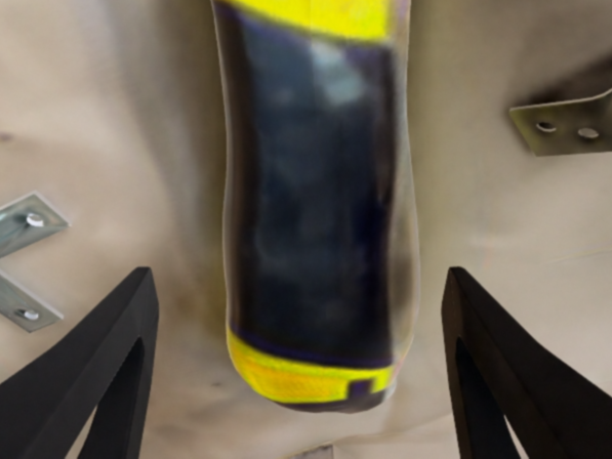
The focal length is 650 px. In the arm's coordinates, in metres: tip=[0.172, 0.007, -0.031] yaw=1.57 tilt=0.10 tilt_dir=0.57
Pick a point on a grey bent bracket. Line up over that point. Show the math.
Grey bent bracket: pixel (568, 140)
Where the gripper would land: (298, 265)
Gap right in the picture: about 0.058 m
Gap up in the picture: about 0.025 m
Picture right, in the arm's axes = (cos(yaw), sin(yaw)) = (cos(1.57), sin(1.57)) = (0.001, 1.000)
Picture up, in the arm's axes = (-sin(yaw), cos(yaw)) = (-1.000, 0.001)
Move = gap right * picture right + gap up * picture up = 0.058 * (0.001, 1.000) + 0.025 * (-1.000, 0.001) = (-0.025, 0.058) m
Goal = tip + move = (0.172, 0.007) + (-0.025, 0.058) = (0.147, 0.065) m
Distance to move = sqrt((-0.025)^2 + 0.058^2) = 0.063 m
Lined up before moving (within 0.02 m)? 0.063 >= 0.02, so no
